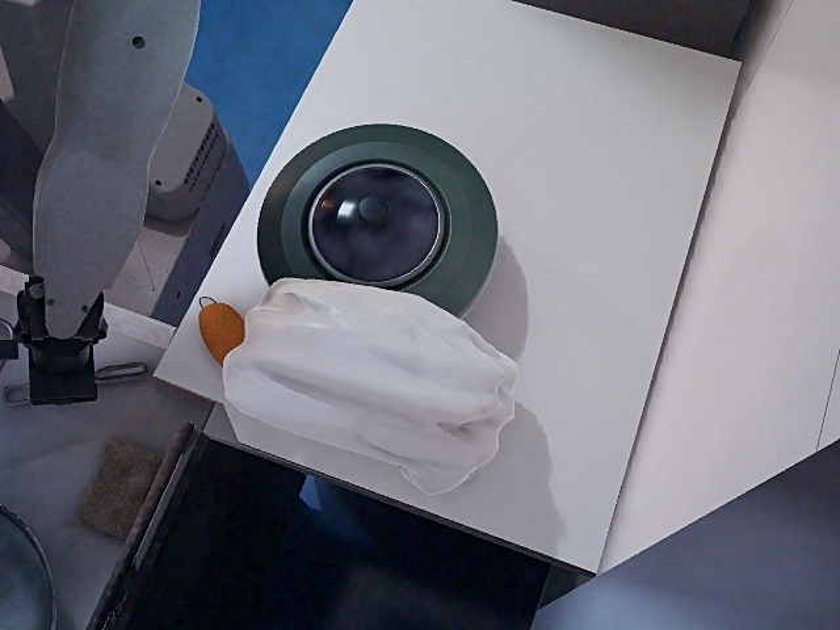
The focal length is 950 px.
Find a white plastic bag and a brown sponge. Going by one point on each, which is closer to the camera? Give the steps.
White plastic bag: at (454, 382), depth ≈ 89.1 cm
Brown sponge: at (130, 482), depth ≈ 105.4 cm
Compare the depths: 89.1 < 105.4
Closer to the camera: white plastic bag
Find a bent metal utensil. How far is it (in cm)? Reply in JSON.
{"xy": [104, 374], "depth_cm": 111.1}
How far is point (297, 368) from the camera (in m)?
0.89
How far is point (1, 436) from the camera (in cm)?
109.7
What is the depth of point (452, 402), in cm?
88.1
